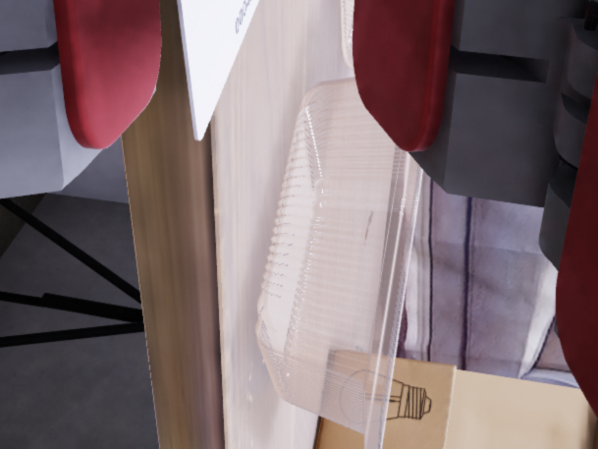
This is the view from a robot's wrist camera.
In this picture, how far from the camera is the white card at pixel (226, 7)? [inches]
The depth is 7.6 inches.
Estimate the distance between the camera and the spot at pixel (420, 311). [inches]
Roughly 50.9 inches from the viewpoint.
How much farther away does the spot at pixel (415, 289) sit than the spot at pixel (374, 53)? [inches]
Approximately 44.9 inches.
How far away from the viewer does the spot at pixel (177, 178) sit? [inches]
About 8.7 inches from the camera.
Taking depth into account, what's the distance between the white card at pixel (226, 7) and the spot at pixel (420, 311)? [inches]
Roughly 44.4 inches.
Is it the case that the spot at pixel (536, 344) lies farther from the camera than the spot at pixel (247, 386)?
Yes.
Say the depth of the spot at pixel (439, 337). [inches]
It's 51.5 inches away.
